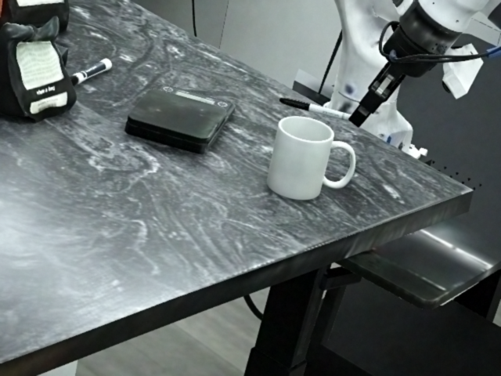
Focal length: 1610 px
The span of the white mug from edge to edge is 0.4 ft.
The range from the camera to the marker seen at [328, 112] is 8.2 ft.
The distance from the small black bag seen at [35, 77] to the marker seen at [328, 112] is 1.5 ft.
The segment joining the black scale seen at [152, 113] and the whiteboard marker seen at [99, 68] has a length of 0.6 ft.
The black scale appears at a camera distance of 7.9 ft.
